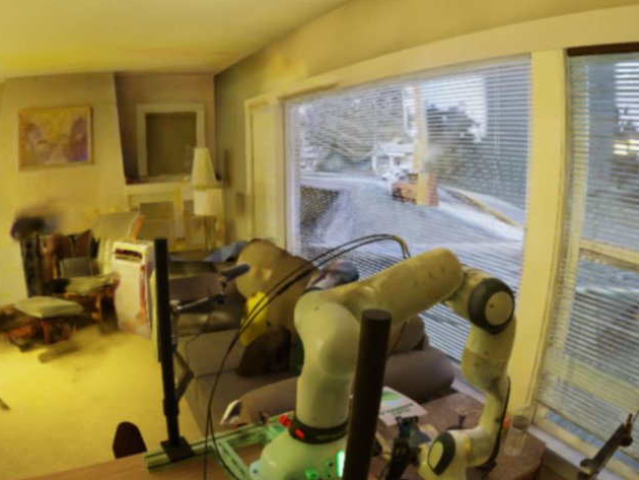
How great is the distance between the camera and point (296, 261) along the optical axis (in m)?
2.690

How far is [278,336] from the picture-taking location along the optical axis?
2.150 m

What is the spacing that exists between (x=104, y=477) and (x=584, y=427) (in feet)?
5.084

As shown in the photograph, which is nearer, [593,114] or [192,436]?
[593,114]

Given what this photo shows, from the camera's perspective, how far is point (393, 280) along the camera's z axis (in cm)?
85.8

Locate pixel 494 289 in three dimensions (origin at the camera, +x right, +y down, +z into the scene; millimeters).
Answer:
(339, 90, 840)

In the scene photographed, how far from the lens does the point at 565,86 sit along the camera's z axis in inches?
54.65

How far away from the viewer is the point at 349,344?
75.7 cm

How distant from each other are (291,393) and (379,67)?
1.694 metres

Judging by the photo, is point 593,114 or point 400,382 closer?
point 593,114

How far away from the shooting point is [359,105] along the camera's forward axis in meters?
2.576

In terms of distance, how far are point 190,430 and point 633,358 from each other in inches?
86.45

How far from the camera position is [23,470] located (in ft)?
5.781

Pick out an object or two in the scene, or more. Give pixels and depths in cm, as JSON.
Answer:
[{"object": "dark pillow", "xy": [255, 357], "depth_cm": 211.6}, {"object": "window blind", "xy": [580, 372], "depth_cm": 141.0}]

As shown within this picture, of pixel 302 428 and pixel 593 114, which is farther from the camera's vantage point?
pixel 593 114

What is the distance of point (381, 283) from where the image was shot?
859 mm

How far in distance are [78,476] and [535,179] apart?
5.583 ft

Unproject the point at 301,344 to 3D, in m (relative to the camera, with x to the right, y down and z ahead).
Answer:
(-0.078, 0.477, 2.057)
